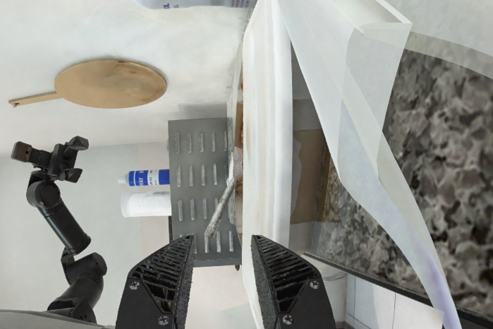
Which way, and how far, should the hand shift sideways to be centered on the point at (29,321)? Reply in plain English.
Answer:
I'd say 252 mm to the left.
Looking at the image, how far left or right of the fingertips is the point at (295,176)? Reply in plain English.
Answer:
Should be 64 mm to the right.
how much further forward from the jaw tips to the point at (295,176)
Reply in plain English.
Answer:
About 80 mm, forward only.
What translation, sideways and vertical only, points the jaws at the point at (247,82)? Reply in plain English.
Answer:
Jog 32 mm to the right and 68 mm up.
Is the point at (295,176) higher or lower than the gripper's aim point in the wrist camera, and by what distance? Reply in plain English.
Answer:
Go 5 mm up.
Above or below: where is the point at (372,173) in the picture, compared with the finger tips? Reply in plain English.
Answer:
In the picture, the point at (372,173) is above the finger tips.
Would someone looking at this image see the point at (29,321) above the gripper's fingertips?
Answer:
No.
